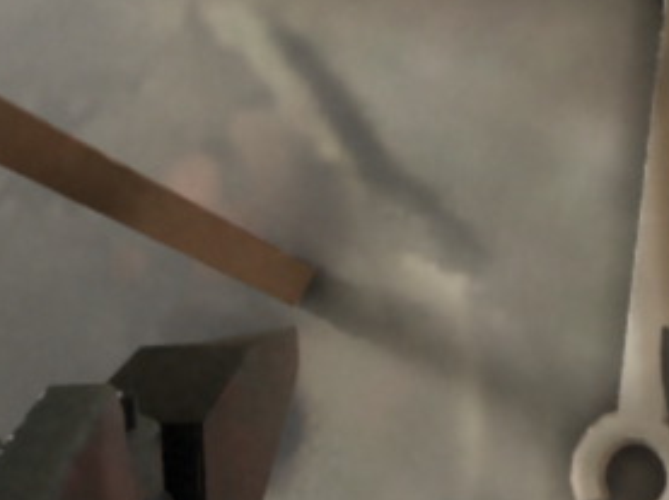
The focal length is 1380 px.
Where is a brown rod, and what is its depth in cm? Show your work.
Pixel: (15, 141)
Opposite edges: (79, 202), (105, 154)
Apparent size = sqrt((105 - 79)**2 + (202 - 154)**2) = 55 px
Physical size ~ 1.3 cm
Distance from the camera = focal length * physical size / apparent size = 1380 * 1.3 / 55 = 32.6 cm
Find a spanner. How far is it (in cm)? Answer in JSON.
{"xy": [646, 363], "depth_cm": 38.0}
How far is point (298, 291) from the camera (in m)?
0.422
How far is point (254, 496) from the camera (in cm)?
15.3
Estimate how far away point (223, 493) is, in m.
0.136
